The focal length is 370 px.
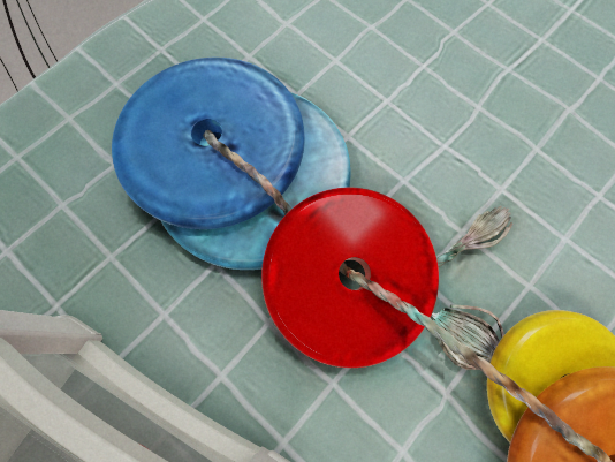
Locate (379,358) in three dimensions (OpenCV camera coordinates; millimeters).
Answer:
(37, 65, 184)

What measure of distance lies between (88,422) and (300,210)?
0.121 metres

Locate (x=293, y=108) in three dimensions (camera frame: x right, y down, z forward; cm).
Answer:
(-0.8, -7.1, 21.6)

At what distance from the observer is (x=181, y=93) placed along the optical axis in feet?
0.733

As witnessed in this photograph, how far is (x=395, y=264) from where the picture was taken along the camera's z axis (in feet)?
0.630

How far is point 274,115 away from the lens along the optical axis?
0.705ft

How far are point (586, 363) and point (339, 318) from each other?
0.398 ft

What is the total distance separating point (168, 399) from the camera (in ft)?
0.598

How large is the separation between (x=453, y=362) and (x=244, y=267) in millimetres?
123

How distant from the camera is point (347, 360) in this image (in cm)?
18.2

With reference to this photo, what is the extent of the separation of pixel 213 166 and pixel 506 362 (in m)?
0.179

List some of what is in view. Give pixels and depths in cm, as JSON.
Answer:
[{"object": "red disc", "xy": [332, 224], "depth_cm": 19.4}, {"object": "blue disc", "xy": [242, 107], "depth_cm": 21.8}]

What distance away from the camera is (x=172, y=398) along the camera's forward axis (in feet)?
0.611

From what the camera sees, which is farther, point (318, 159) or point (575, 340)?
point (318, 159)

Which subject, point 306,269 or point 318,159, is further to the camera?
point 318,159

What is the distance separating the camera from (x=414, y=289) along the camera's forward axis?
0.190 metres

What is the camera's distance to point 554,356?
0.166m
